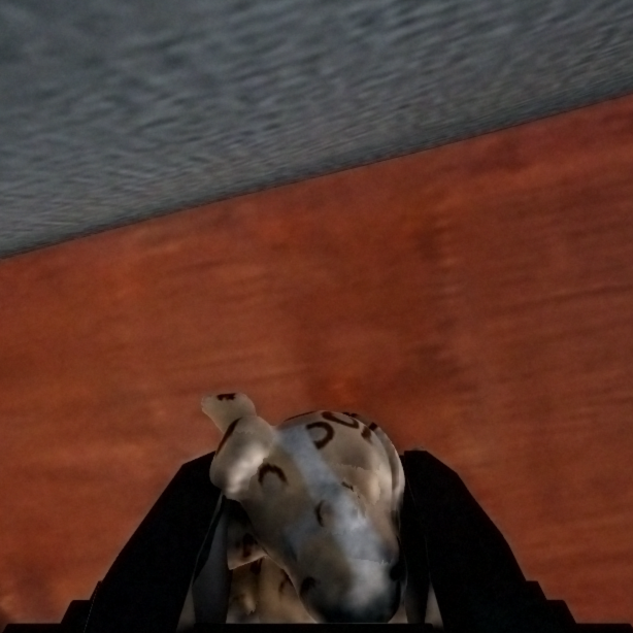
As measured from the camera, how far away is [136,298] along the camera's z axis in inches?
6.53

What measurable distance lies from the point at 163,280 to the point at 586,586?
17.7 cm

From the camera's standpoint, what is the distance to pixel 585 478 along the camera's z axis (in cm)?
16.1

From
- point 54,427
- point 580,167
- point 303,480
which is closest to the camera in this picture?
point 303,480

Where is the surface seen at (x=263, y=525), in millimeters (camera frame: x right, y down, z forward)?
(-10, 41, 94)

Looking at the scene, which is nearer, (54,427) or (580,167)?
(580,167)

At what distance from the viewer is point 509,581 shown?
75 mm

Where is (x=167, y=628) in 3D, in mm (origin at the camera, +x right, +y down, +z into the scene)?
(-21, 43, 68)

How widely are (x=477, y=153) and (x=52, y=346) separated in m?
0.16

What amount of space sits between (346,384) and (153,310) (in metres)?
0.07

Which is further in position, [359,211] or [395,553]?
[359,211]

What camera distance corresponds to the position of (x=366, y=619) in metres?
0.08

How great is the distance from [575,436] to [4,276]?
20.2cm

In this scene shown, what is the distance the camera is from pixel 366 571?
8.1 cm

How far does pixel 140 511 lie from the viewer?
17.5cm

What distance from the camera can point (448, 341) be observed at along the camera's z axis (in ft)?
0.52

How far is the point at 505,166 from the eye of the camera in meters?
0.15

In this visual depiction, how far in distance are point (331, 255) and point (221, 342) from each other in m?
0.05

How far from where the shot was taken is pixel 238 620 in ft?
0.32

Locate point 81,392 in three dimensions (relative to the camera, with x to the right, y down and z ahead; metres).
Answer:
(-0.084, 0.027, 0.171)

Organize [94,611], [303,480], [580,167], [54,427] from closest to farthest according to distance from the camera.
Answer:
1. [94,611]
2. [303,480]
3. [580,167]
4. [54,427]

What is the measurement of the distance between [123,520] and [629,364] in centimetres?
18.2

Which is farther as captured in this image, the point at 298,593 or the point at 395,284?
the point at 395,284
